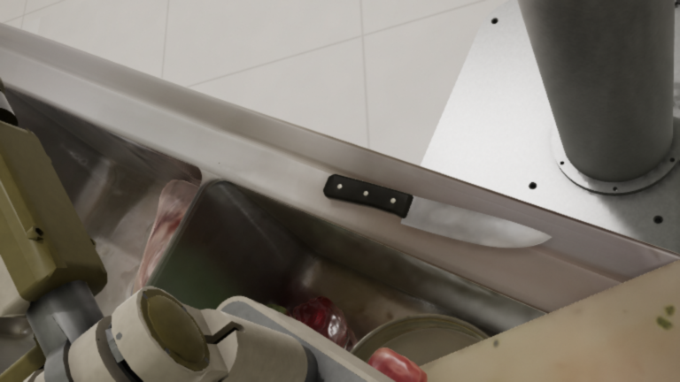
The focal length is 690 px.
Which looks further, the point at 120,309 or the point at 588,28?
the point at 588,28

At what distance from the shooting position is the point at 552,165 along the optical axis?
1.08 m

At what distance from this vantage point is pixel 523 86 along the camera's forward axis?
1.15 meters

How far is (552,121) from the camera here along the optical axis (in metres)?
1.11

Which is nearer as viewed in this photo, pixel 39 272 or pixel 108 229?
pixel 39 272

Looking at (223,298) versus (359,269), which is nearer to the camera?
(223,298)

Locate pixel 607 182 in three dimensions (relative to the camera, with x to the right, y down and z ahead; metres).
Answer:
(0.400, -0.013, 1.025)

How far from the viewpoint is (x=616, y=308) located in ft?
1.85

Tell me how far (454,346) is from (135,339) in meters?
0.58

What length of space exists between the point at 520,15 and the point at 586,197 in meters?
0.36

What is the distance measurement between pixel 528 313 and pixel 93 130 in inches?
27.42

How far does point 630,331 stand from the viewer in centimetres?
55.3

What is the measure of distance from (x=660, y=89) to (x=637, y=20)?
179 mm

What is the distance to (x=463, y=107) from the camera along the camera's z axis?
118.4 cm

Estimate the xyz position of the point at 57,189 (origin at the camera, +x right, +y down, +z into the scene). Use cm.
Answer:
(-15.5, -0.1, 37.6)

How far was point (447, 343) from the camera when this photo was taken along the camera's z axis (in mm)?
824

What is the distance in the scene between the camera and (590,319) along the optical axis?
22.37 inches
